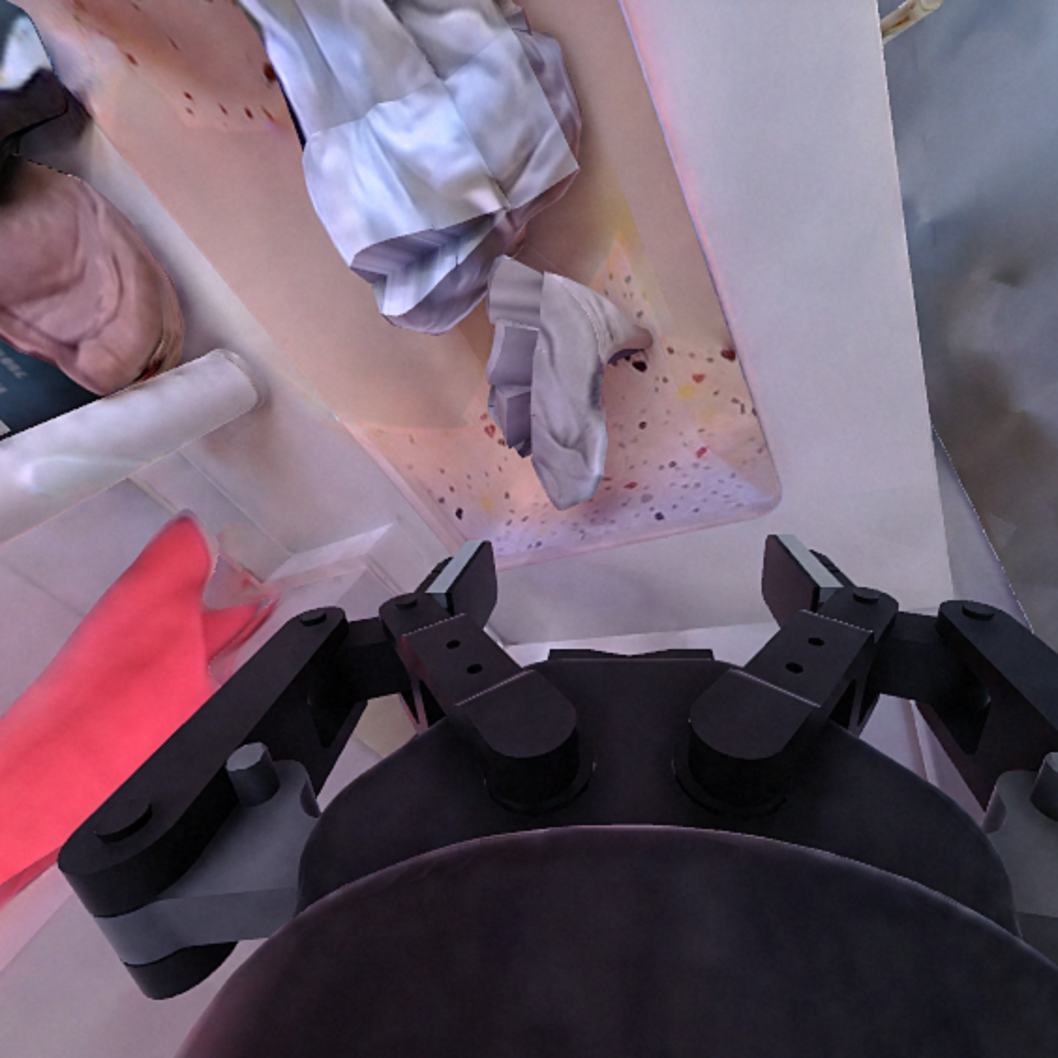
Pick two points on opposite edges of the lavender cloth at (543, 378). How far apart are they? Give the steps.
Actual size ≈ 12.8 cm
Edge pixels: (517, 452), (579, 283)
Size in pixels = √((579 - 517)² + (452 - 283)²) = 180 px
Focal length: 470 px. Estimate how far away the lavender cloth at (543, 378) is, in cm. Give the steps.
Distance = focal length × actual size / size in pixels = 470 × 12.8 / 180 = 33.4 cm
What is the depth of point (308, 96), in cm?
26.4
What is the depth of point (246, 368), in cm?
36.4
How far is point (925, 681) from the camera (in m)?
0.095
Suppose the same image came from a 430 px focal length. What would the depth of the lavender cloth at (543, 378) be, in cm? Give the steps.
Distance = focal length × actual size / size in pixels = 430 × 12.8 / 180 = 30.6 cm
